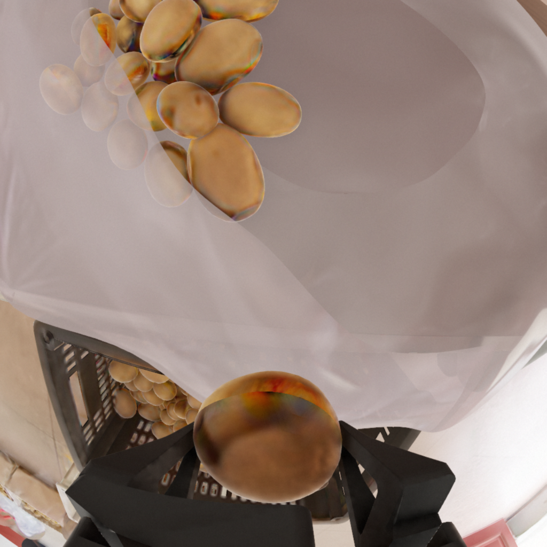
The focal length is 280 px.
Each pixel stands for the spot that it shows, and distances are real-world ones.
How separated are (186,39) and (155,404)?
20.51 inches

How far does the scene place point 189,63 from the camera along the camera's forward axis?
0.163 metres

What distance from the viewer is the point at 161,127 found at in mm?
196

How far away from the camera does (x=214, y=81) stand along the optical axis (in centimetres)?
17.6

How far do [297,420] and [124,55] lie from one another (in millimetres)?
278

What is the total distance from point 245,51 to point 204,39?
0.106ft

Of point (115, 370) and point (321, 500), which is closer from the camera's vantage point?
point (115, 370)

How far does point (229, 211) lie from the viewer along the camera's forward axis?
8.05 inches

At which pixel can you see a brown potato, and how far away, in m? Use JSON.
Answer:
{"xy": [239, 435], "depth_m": 0.098}

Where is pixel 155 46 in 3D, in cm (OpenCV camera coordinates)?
(-8.6, -16.5, 14.6)

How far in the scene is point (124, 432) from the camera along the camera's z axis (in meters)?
0.465

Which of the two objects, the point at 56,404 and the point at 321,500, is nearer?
the point at 56,404

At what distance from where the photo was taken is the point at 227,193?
0.641 feet

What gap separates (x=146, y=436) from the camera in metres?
0.476

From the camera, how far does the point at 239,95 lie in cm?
18.0

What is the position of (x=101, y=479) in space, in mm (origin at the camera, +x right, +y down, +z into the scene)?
(-50, 60, 57)

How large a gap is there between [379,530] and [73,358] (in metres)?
0.424

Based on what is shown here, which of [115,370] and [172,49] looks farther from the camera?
[115,370]
